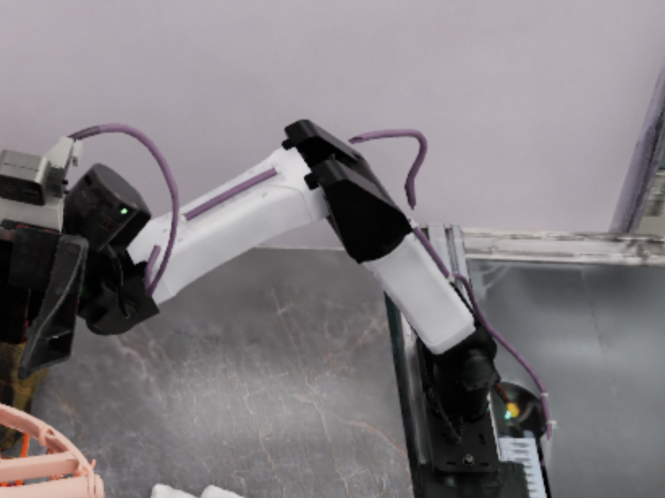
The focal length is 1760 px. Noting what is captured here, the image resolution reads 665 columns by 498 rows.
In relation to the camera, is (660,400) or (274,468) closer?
(274,468)

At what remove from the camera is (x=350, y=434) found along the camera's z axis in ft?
6.27

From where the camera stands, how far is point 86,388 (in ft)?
6.27

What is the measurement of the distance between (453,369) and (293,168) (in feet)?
1.18

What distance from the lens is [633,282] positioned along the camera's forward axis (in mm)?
2140

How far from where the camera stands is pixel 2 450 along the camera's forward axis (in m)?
1.82

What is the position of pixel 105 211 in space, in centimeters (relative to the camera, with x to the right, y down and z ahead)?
(-19.3, -3.3, 149.2)

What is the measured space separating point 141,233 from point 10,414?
13.62 inches

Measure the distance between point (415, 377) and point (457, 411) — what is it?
3.82 inches

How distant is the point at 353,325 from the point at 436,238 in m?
0.19

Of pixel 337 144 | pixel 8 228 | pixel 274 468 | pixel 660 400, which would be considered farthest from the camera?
pixel 660 400

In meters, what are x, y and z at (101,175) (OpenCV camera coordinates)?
(-0.198, -0.063, 1.500)

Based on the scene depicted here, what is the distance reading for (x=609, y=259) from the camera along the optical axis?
216.9cm

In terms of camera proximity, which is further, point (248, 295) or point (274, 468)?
point (248, 295)

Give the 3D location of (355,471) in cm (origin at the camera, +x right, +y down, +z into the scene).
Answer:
(2.4, 23.6, 187.3)

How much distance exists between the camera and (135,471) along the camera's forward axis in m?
1.83

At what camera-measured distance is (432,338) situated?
1.80m

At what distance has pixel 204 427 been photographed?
1892 mm

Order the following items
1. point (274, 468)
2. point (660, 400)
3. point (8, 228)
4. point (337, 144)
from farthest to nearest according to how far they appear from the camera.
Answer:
1. point (660, 400)
2. point (274, 468)
3. point (337, 144)
4. point (8, 228)

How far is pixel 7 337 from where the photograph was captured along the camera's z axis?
144.5 cm

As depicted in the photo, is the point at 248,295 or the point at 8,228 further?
the point at 248,295

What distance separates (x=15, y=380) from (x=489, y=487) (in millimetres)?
516

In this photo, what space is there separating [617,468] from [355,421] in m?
0.28
